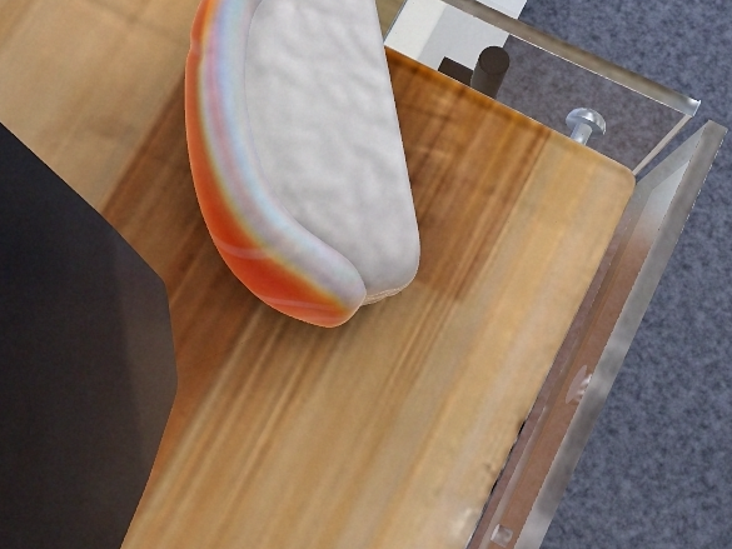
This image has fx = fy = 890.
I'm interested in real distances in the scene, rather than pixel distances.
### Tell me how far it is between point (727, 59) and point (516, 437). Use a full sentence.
distance from point (727, 59) to point (516, 437) is roughly 0.77 metres

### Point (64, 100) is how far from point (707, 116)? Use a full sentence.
The distance separating point (707, 116) and point (64, 100) is roughly 0.75 metres.

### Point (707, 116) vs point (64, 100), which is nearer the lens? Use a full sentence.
Weighing point (707, 116) against point (64, 100) for camera distance, the nearer is point (64, 100).

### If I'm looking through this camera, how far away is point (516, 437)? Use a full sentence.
Point (516, 437) has a depth from the camera of 0.14 metres.

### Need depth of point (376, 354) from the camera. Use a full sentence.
The distance from the camera to point (376, 354) is 0.14 metres.

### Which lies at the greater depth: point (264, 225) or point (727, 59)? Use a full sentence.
Of point (264, 225) and point (727, 59), the one sitting further away is point (727, 59).

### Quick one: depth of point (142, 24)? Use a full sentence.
From the viewpoint of this photo, point (142, 24) is 0.16 metres away.

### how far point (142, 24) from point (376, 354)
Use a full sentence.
From point (142, 24) to point (376, 354) it is 0.07 metres.

